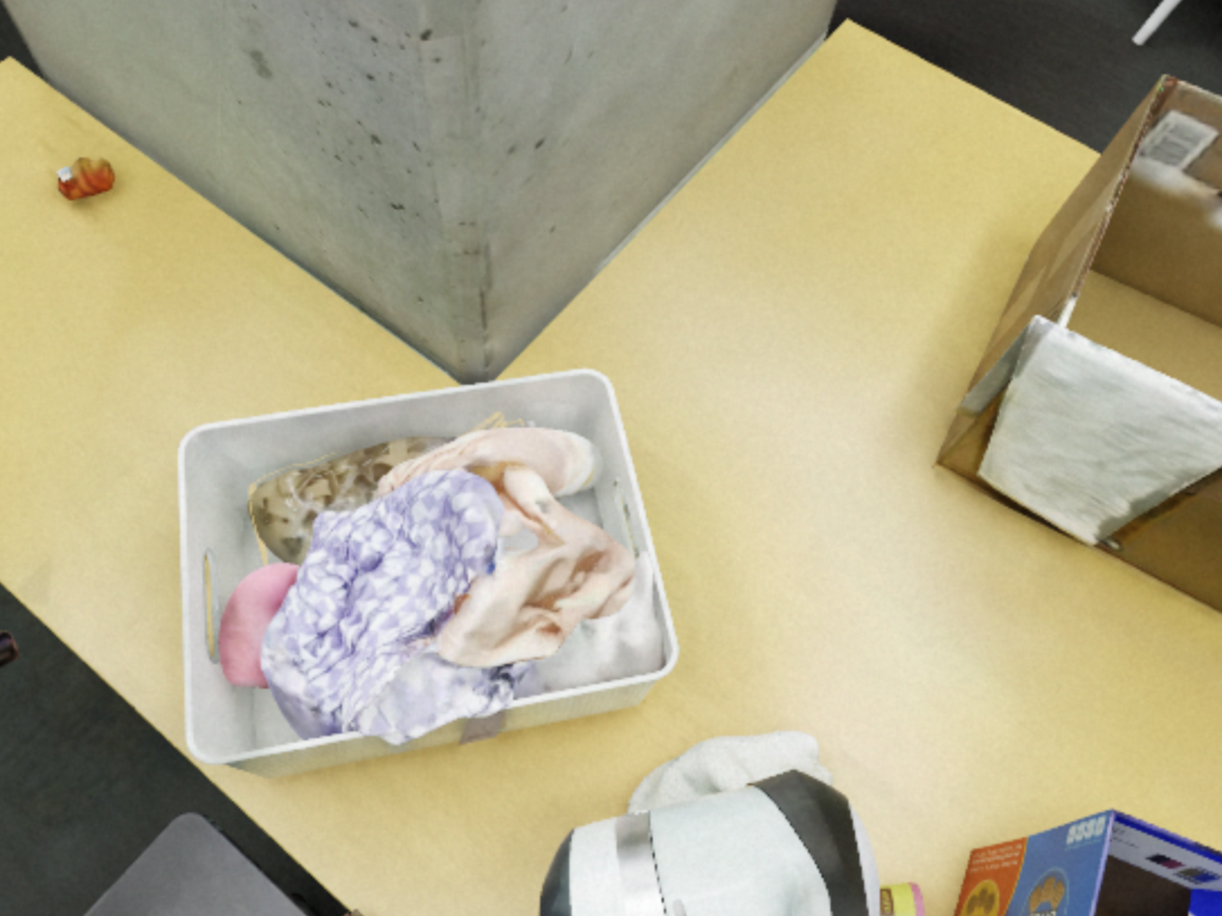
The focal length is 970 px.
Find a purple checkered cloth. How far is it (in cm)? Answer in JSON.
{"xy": [446, 527], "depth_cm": 74.5}
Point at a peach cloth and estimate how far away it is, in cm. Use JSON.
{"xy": [536, 586], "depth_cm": 71.4}
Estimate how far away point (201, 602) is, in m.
0.802
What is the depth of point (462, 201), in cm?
80.6
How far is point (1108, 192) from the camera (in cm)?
90.2
